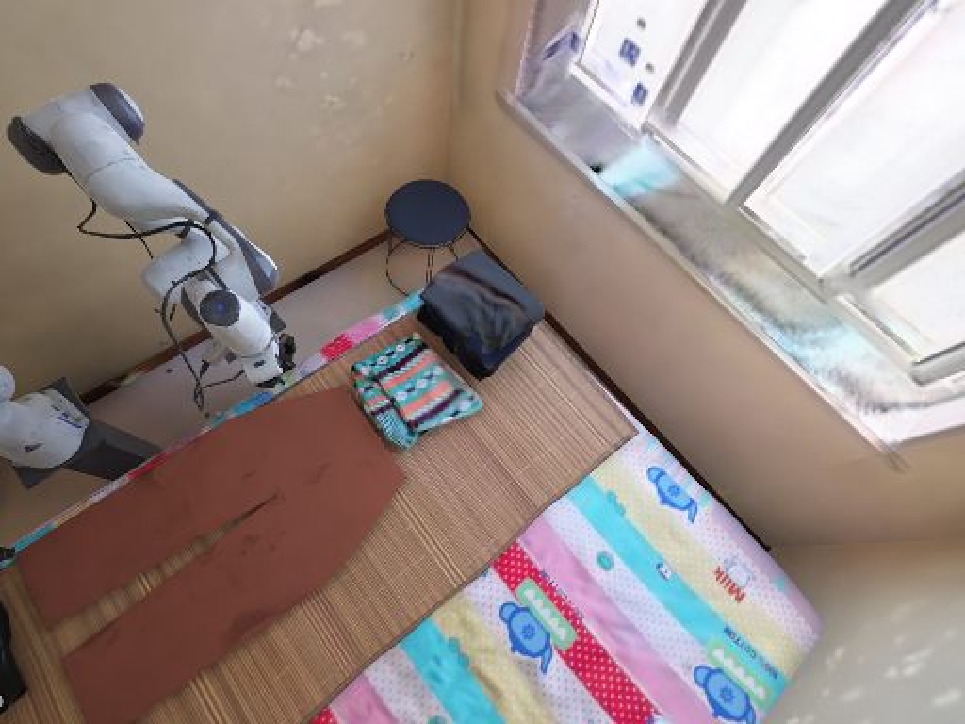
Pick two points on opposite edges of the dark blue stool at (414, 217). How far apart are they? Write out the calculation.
True size ~ 33.1 cm
Edge pixels: (384, 216), (466, 220)
Size in the image = sqrt((466 - 384)**2 + (220 - 216)**2) = 82 px
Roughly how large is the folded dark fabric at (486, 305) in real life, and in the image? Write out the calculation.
True size ~ 30.6 cm
Edge pixels: (445, 266), (517, 335)
Size in the image = sqrt((517 - 445)**2 + (335 - 266)**2) = 100 px
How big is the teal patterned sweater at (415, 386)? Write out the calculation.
True size ~ 28.4 cm
Edge pixels: (367, 414), (452, 367)
Size in the image = sqrt((452 - 367)**2 + (414 - 367)**2) = 97 px
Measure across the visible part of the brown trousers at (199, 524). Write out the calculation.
True size ~ 52.0 cm
Edge pixels: (159, 462), (264, 627)
Size in the image = sqrt((264 - 159)**2 + (627 - 462)**2) = 196 px
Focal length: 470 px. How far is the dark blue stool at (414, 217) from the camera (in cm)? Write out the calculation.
Depth = focal length * true size / size in the image = 470 * 33.1 / 82 = 189.7 cm
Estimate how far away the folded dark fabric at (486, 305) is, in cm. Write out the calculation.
Depth = focal length * true size / size in the image = 470 * 30.6 / 100 = 143.8 cm
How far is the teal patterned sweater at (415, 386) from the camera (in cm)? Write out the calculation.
Depth = focal length * true size / size in the image = 470 * 28.4 / 97 = 137.6 cm
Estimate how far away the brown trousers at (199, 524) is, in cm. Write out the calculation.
Depth = focal length * true size / size in the image = 470 * 52.0 / 196 = 124.7 cm
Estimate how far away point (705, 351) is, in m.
1.540
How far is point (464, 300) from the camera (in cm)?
140.4
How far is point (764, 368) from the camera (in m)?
1.392
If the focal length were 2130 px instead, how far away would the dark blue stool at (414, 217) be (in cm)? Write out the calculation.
Depth = focal length * true size / size in the image = 2130 * 33.1 / 82 = 859.8 cm
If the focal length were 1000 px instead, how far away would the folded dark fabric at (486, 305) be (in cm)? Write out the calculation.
Depth = focal length * true size / size in the image = 1000 * 30.6 / 100 = 306.0 cm
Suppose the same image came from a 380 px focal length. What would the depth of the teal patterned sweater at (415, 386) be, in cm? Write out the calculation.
Depth = focal length * true size / size in the image = 380 * 28.4 / 97 = 111.3 cm
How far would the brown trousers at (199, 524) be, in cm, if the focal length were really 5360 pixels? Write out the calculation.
Depth = focal length * true size / size in the image = 5360 * 52.0 / 196 = 1422.0 cm
